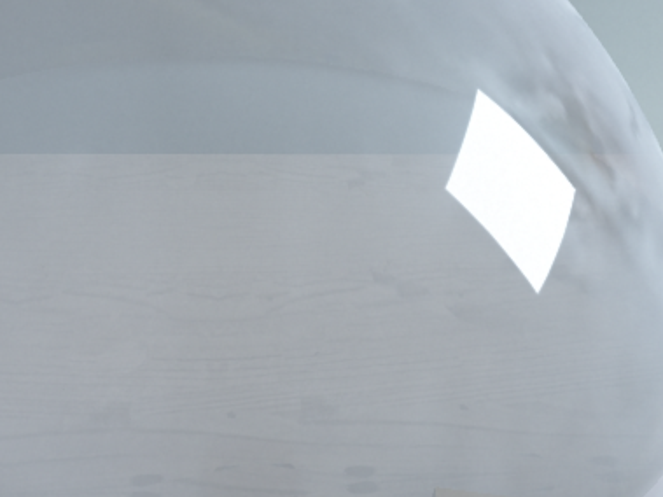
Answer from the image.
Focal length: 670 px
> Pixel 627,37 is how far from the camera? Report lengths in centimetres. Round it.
96 centimetres, roughly.
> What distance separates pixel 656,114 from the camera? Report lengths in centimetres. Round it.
Its depth is about 104 centimetres.
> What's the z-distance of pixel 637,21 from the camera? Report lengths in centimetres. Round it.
It's about 95 centimetres away.
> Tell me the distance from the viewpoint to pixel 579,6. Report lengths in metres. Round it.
The depth is 0.93 metres.
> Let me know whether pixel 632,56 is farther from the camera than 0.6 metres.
yes
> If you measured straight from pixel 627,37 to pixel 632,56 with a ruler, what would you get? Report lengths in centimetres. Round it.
Estimated: 3 centimetres.
